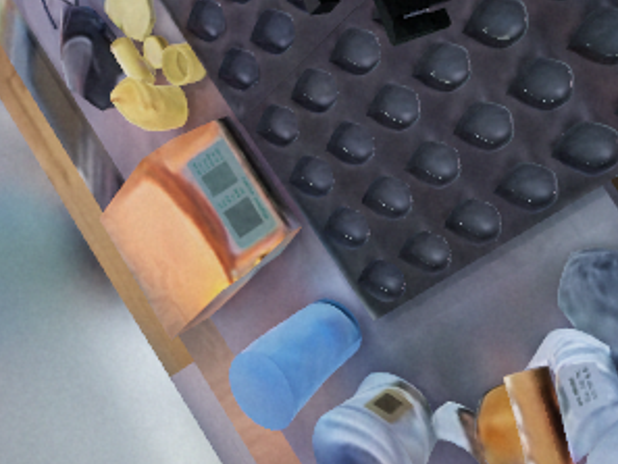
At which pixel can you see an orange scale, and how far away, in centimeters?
(167, 232), 131.5 centimeters

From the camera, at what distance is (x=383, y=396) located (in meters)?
1.18

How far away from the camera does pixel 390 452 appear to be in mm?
1121

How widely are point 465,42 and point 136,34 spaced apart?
2.101 ft

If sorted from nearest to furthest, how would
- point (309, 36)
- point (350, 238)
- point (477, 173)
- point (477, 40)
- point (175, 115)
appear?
point (477, 40), point (477, 173), point (309, 36), point (350, 238), point (175, 115)

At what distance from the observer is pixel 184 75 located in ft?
4.28

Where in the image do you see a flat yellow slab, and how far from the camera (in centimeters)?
(130, 7), 132.4 centimeters

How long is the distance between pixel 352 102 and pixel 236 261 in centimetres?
34.6

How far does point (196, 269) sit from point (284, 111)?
311 mm

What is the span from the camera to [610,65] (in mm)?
867

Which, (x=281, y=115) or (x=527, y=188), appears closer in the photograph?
(x=527, y=188)

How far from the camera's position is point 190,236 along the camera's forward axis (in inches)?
50.59

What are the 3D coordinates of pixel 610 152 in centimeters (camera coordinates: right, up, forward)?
(37.5, 9.8, 91.7)

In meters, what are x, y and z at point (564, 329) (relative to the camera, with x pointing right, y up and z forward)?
(0.347, -0.133, 1.021)

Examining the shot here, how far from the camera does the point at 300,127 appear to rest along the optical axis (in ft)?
3.84

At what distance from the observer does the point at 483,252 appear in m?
1.05

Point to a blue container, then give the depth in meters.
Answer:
(311, 333), 1.189 meters

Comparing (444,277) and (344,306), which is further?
(344,306)

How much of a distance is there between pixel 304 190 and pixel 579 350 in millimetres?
483

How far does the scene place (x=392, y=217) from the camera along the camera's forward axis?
1132 millimetres
